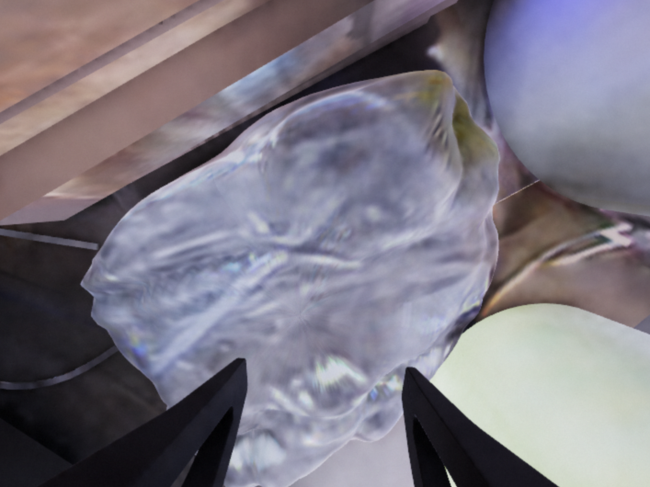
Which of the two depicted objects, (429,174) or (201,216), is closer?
(429,174)

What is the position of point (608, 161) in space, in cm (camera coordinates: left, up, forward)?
(-17.0, 4.9, 17.6)

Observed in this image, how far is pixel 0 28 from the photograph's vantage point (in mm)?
93

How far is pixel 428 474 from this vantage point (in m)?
0.084

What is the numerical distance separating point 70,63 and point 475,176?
195mm

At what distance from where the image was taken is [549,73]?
179 mm

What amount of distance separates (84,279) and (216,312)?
9.0cm

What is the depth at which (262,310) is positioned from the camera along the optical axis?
0.207 m

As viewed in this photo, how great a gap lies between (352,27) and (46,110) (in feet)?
0.461

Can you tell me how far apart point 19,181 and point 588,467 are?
296mm

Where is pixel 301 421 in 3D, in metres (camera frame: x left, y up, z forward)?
(0.015, -0.115, 0.198)

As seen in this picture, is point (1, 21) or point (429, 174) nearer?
point (1, 21)

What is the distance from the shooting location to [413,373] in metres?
0.097

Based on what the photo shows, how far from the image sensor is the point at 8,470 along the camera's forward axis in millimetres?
246

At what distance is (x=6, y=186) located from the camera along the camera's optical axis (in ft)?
0.491

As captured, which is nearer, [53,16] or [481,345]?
[53,16]

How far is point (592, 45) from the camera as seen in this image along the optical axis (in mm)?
146
